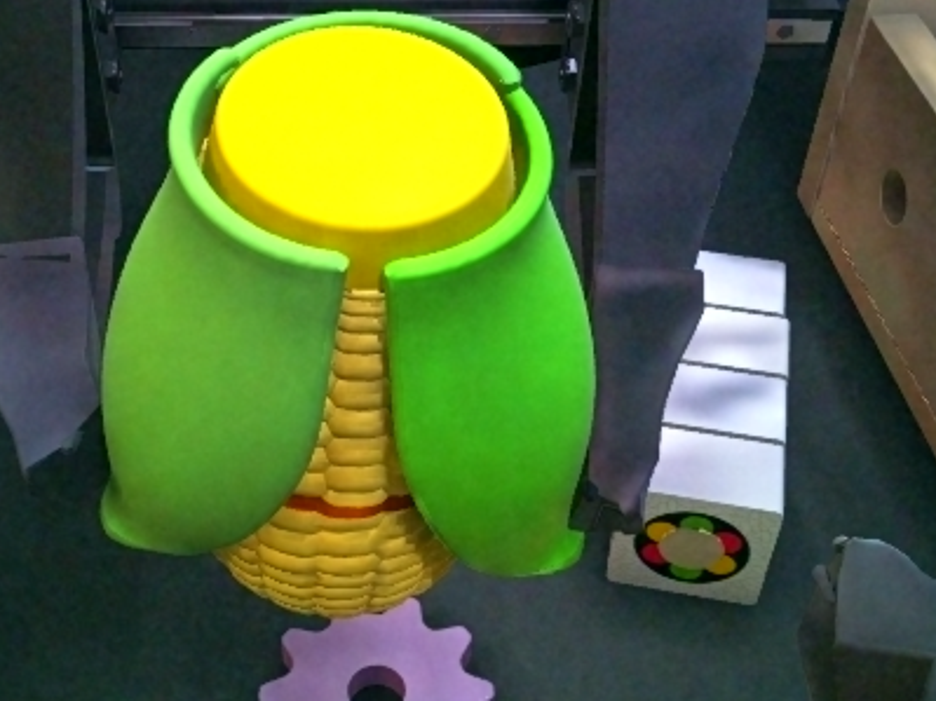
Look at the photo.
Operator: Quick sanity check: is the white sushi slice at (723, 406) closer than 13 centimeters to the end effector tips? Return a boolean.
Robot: False
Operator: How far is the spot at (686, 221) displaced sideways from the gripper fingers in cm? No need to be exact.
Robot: 4 centimeters right.
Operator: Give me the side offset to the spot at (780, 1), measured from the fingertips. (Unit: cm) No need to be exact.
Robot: 6 centimeters right.
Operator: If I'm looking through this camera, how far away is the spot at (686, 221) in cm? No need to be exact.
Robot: About 16 centimeters.
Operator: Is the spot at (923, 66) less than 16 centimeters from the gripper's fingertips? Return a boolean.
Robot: False
